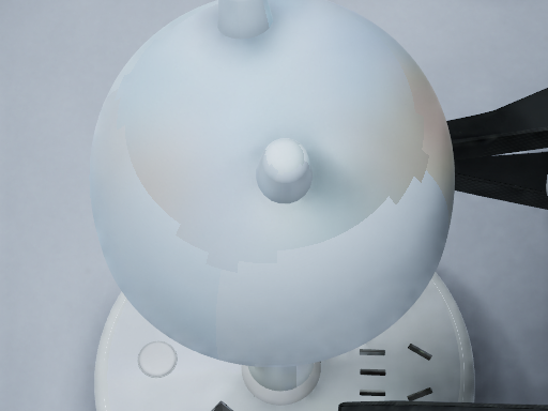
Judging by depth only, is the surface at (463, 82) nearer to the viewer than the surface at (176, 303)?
nope
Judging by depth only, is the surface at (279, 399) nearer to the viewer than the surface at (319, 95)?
nope
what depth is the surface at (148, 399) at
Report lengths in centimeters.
In this image, the depth of the surface at (148, 399) is roughly 58.5 centimeters.
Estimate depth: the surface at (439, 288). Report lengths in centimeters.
The scene depth at the surface at (439, 288) is 59.8 centimeters.
